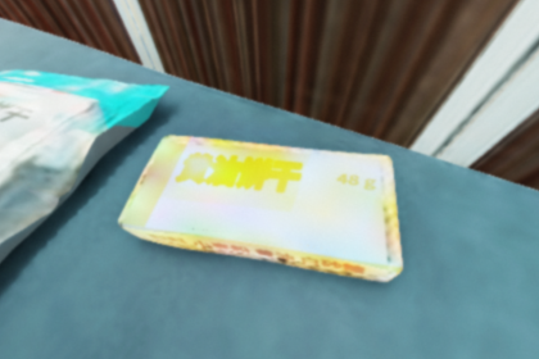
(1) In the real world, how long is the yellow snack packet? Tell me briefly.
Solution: I'd guess 14.7 cm.
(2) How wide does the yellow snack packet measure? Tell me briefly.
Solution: It's about 7.1 cm across.
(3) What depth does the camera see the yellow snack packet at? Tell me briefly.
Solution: Somewhere near 11.9 cm.
